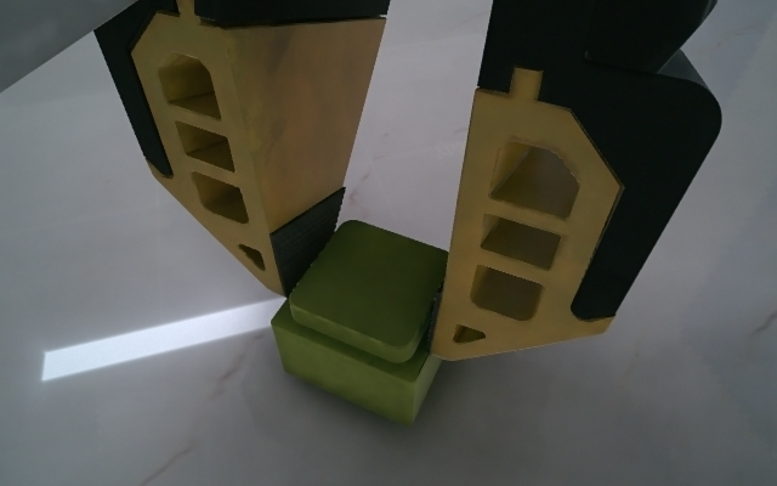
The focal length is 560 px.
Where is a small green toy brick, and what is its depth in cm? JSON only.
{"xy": [358, 312], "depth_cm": 10.7}
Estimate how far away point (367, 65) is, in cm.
12.0
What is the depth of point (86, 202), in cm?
16.3
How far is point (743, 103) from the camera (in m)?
0.197
